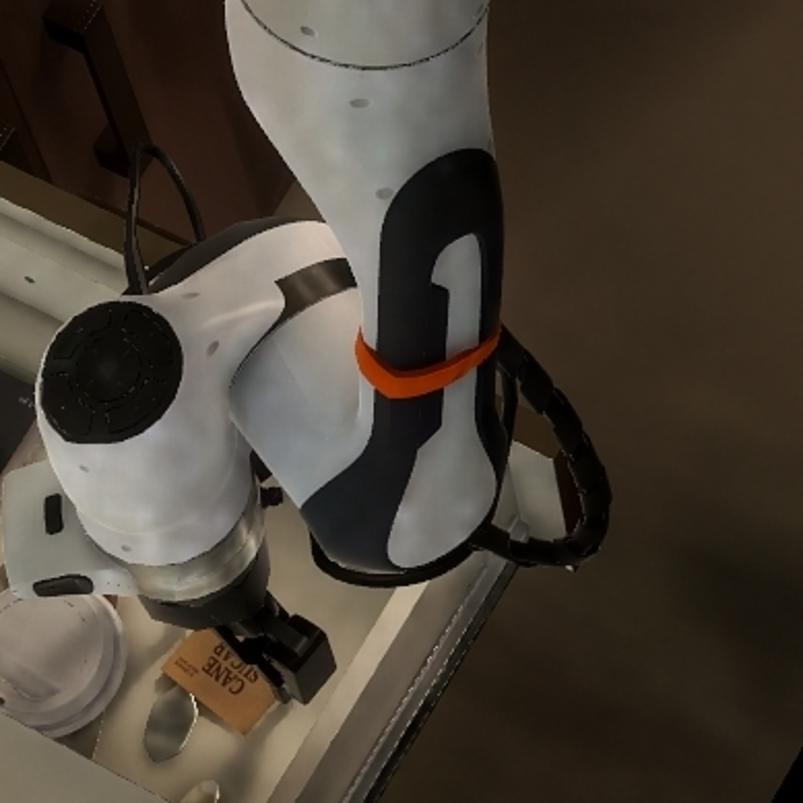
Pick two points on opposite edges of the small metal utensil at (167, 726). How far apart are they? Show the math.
Real size ≈ 4.3 cm
Edges: (151, 759), (186, 689)
Size in the image = √((186 − 151)² + (759 − 689)²) = 78 px
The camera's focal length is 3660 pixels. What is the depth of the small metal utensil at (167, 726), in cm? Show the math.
Distance from the camera = focal length × real size ÷ size in the image = 3660 × 4.3 ÷ 78 = 201.8 cm
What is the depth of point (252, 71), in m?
1.532
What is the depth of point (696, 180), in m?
2.862
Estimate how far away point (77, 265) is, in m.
2.004
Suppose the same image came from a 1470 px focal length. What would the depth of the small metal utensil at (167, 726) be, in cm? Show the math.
Distance from the camera = focal length × real size ÷ size in the image = 1470 × 4.3 ÷ 78 = 81.0 cm
